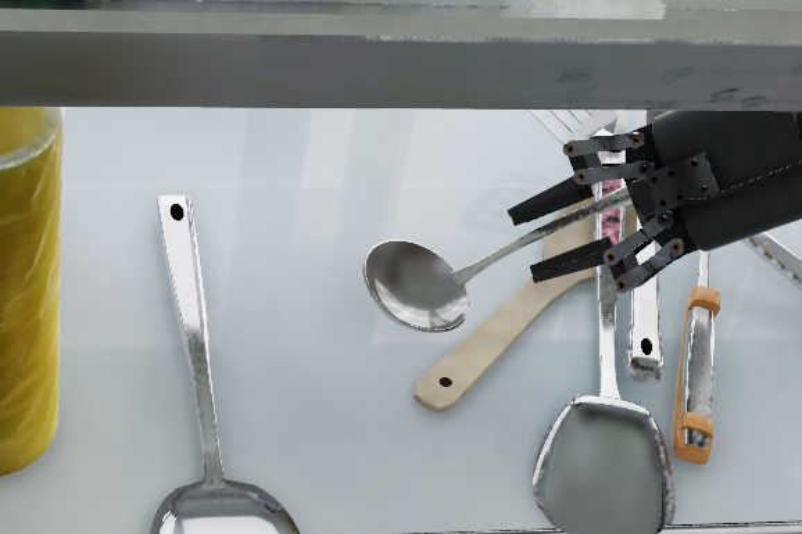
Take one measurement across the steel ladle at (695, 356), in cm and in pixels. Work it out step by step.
Real size ≈ 2.5 cm
Edge pixels: (679, 356), (715, 358)
Size in the image = √((715 - 679)² + (358 - 356)²) = 36 px
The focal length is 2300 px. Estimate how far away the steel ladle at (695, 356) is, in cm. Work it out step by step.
Depth = focal length · real size / size in the image = 2300 · 2.5 / 36 = 159.7 cm
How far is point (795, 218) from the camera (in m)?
1.465
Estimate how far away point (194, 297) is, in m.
1.541
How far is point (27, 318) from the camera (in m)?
1.346
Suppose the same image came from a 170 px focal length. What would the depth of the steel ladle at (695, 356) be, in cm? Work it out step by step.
Depth = focal length · real size / size in the image = 170 · 2.5 / 36 = 11.8 cm
